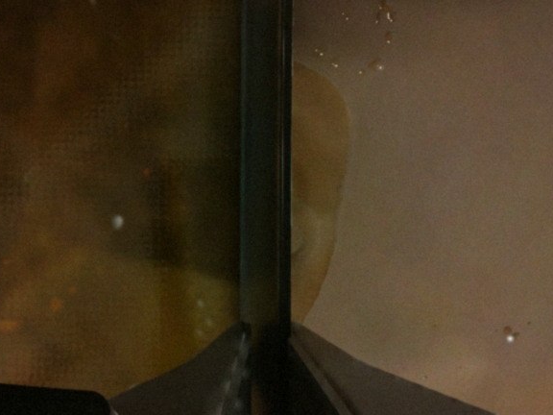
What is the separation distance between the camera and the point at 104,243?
0.131 meters

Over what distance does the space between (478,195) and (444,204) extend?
0.011 metres

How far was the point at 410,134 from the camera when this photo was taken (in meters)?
0.197

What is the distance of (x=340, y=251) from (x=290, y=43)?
106 mm

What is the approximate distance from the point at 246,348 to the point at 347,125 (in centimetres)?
11.9

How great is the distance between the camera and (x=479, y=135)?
200 mm

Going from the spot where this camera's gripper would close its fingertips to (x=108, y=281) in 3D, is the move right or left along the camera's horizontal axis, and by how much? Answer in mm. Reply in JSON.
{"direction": "left", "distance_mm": 31}

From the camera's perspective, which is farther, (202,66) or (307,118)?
(307,118)

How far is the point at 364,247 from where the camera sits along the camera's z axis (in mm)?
194

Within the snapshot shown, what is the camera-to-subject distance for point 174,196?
13.1 centimetres

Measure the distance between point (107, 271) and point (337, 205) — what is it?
0.082m

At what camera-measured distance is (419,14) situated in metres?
0.198

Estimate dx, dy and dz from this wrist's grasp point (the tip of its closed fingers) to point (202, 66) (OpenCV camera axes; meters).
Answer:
(-0.013, -0.051, 0.016)

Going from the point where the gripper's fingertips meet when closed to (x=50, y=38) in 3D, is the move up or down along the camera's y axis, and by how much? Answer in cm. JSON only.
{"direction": "up", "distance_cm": 5.7}

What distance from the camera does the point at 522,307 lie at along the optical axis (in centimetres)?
20.0

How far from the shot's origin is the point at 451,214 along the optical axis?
0.198 meters

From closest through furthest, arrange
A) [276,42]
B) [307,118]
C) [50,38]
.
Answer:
[276,42] < [50,38] < [307,118]

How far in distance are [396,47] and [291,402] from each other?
0.133 metres

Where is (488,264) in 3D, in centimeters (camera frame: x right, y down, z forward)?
(6.2, 1.7, 19.9)

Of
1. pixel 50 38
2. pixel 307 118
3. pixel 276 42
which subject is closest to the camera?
pixel 276 42

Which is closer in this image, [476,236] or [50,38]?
[50,38]

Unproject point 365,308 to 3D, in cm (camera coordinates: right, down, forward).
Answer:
(2.6, 2.9, 19.3)

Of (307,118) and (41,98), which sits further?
(307,118)

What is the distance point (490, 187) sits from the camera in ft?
0.655

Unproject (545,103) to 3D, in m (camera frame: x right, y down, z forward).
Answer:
(0.081, -0.031, 0.203)

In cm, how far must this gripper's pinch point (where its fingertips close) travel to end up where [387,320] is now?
8.7

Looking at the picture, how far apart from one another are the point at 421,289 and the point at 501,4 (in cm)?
8.9
